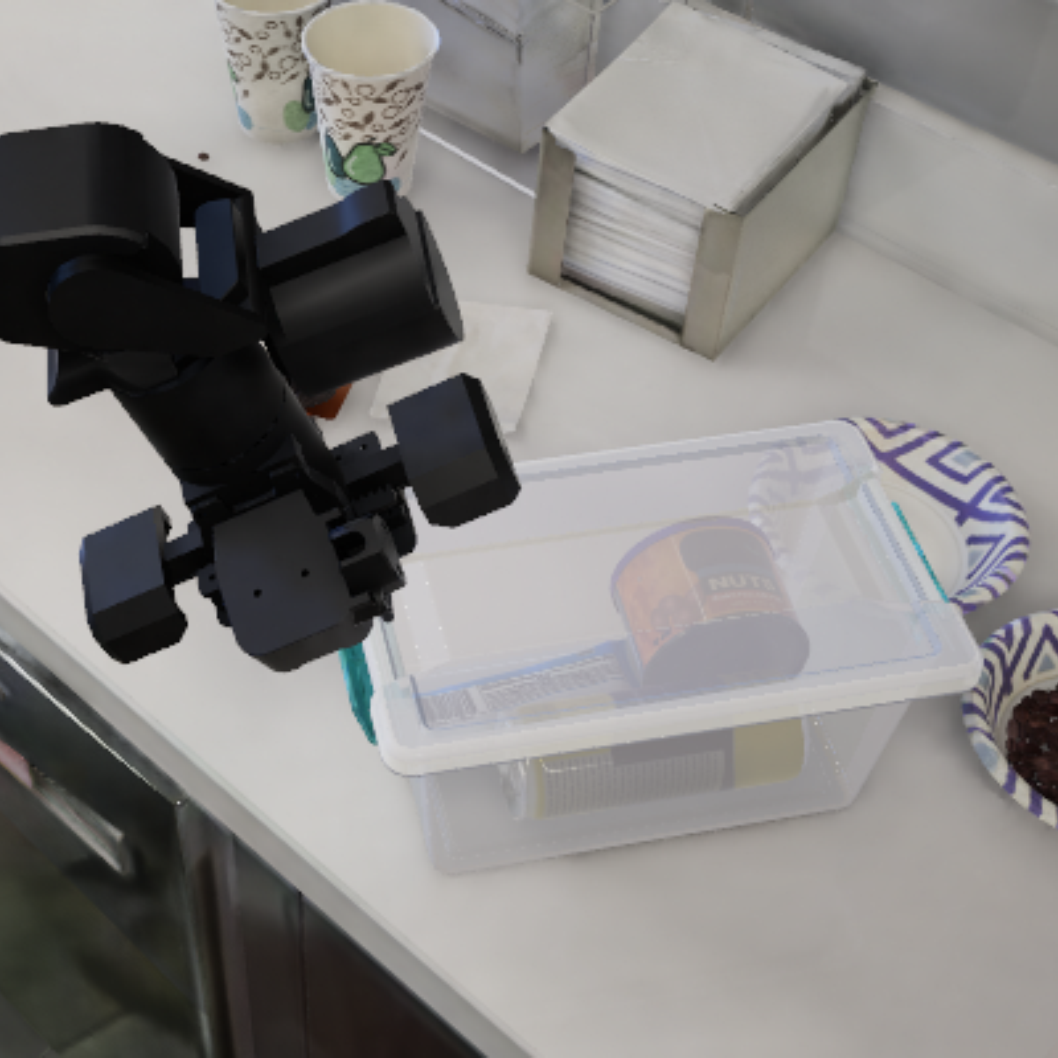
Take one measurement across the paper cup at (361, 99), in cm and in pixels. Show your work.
Real size ≈ 7.2 cm
Opposite edges: (315, 103), (425, 94)
Size in pixels = √((425 − 315)² + (103 − 94)²) = 110 px
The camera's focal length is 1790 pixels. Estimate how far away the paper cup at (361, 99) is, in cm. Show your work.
Depth = focal length × real size / size in pixels = 1790 × 7.2 / 110 = 117.2 cm
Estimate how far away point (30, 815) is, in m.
1.20
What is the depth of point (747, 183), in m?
1.05
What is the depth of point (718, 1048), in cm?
81.3
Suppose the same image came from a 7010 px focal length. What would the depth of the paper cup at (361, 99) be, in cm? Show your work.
Depth = focal length × real size / size in pixels = 7010 × 7.2 / 110 = 458.8 cm
